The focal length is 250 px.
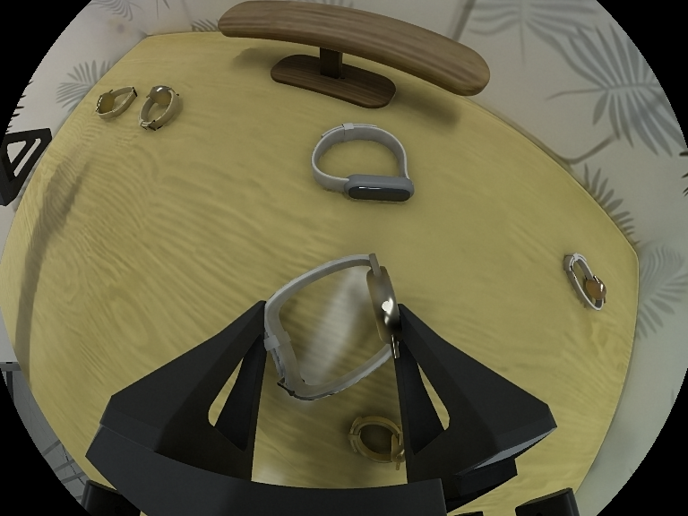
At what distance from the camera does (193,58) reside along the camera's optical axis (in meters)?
0.217

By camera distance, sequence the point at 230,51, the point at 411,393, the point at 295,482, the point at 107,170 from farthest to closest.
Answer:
the point at 230,51 > the point at 107,170 > the point at 295,482 > the point at 411,393

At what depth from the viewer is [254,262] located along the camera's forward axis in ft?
0.529

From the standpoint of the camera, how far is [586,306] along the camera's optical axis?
0.542ft

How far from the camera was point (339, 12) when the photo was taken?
13.7 centimetres

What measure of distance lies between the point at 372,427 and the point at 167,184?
0.250 meters

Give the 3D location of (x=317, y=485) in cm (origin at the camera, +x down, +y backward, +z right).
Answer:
(16.5, -12.6, -1.9)

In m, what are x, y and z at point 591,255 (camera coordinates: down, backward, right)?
(-0.002, -0.179, 0.275)

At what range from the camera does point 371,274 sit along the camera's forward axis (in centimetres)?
9.5

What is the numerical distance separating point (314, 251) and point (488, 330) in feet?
0.457

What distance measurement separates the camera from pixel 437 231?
172 mm

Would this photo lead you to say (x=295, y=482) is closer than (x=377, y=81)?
Yes

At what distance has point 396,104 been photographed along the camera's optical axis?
200 millimetres

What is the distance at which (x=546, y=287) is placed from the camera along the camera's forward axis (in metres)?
0.167

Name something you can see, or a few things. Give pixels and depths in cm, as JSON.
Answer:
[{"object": "small watch", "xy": [397, 433], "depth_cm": 12.5}, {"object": "light strap watch", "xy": [163, 98], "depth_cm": 17.9}, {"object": "white band watch", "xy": [597, 288], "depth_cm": 14.8}, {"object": "white strap watch", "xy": [391, 337], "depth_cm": 8.8}, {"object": "grey band watch", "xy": [361, 189], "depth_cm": 15.8}, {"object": "cream band watch", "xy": [108, 103], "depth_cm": 18.5}]

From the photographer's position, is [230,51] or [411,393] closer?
[411,393]

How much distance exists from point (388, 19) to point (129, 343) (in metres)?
0.337

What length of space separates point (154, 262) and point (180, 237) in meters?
0.031
